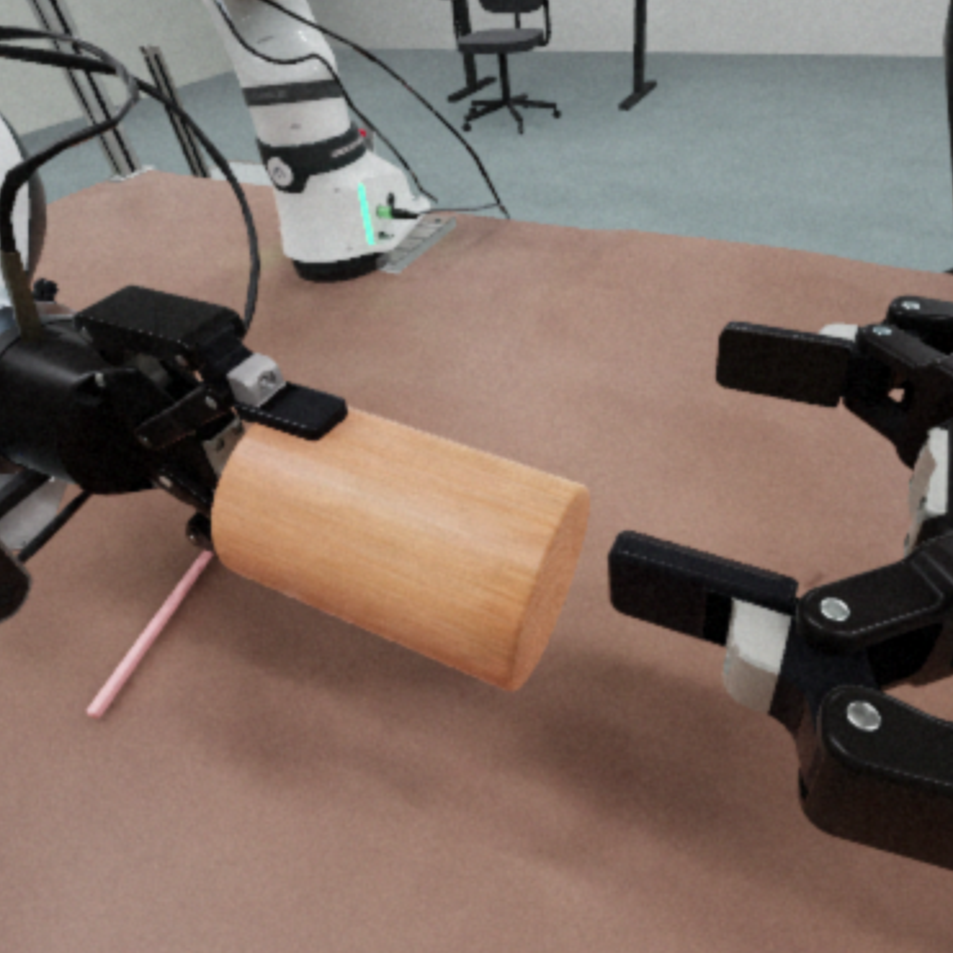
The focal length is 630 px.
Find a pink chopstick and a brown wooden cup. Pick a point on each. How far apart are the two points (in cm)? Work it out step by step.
Pink chopstick: at (94, 712), depth ≈ 39.4 cm
Brown wooden cup: at (354, 549), depth ≈ 22.0 cm
Offset across the image ≈ 25.4 cm
Depth offset = 39.4 - 22.0 = 17.4 cm
Total distance = √(offset across the image² + depth offset²) = √(25.4² + 17.4²) = 30.8 cm
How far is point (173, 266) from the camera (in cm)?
91.1
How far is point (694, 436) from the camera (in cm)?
56.6
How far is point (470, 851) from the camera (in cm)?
33.1
